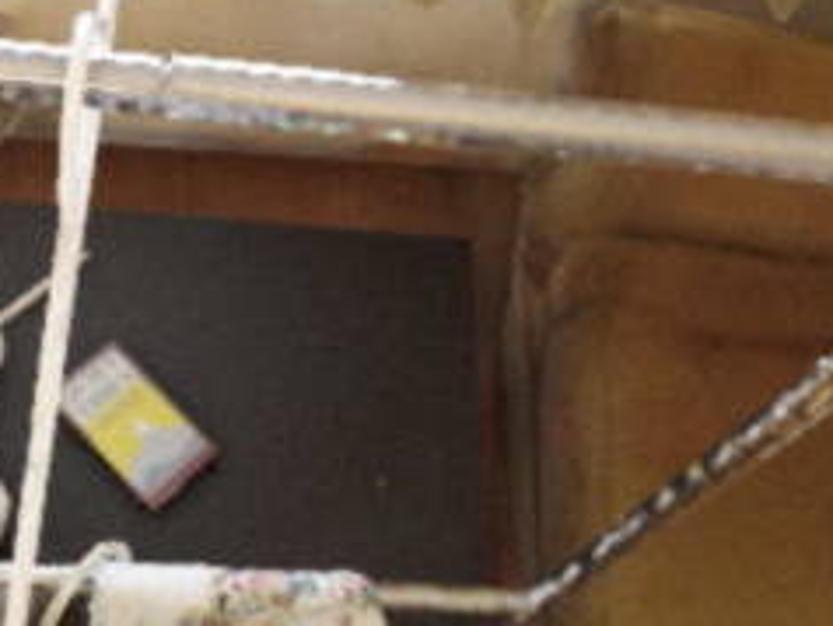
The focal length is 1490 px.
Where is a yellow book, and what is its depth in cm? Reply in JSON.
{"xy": [145, 463], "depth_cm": 170.6}
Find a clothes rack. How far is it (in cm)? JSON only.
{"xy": [701, 145], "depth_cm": 59.4}
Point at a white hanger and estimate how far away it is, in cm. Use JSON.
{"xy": [29, 501], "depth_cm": 64.2}
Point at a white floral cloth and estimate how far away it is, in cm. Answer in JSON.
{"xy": [173, 596], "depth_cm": 125.0}
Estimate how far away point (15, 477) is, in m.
1.694
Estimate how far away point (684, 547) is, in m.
1.779
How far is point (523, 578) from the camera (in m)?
1.980
